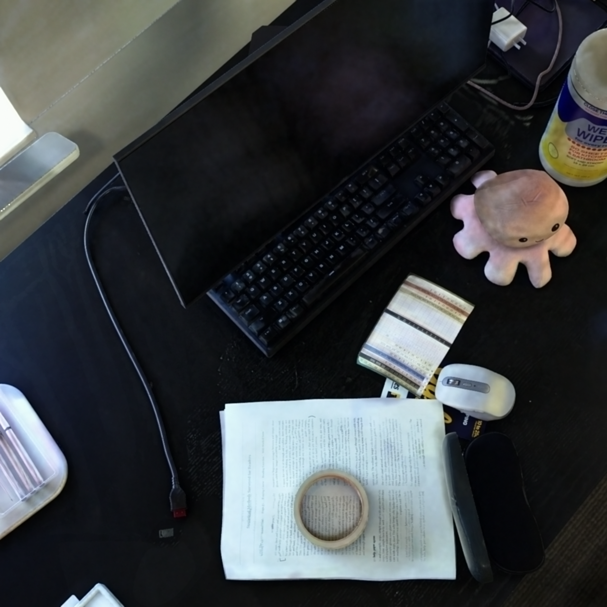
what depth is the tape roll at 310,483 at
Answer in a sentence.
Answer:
The camera sees the tape roll at 310,483 at a depth of 1025 mm.
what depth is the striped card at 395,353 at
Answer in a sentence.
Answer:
The camera sees the striped card at 395,353 at a depth of 1105 mm.
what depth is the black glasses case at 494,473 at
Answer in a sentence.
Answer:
The camera sees the black glasses case at 494,473 at a depth of 1001 mm.
